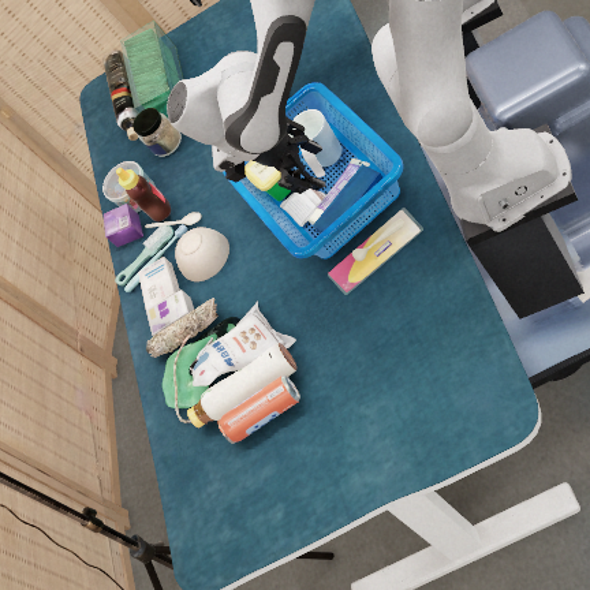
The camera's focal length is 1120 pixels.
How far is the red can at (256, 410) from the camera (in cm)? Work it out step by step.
True span: about 15.9 cm
Opposite edges: (222, 434), (294, 385)
Apparent span = sqrt((294 - 222)^2 + (434 - 385)^2) = 87 px
Depth = focal length * true span / apparent span = 1120 * 15.9 / 87 = 204.7 cm
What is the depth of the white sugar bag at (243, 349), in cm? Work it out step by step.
True span: about 17.6 cm
Opposite edges: (203, 385), (271, 326)
Apparent span = sqrt((271 - 203)^2 + (385 - 326)^2) = 90 px
Depth = focal length * true span / apparent span = 1120 * 17.6 / 90 = 219.0 cm
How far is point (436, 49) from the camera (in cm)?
168.4
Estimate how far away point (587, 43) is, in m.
2.20
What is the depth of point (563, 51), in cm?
211.7
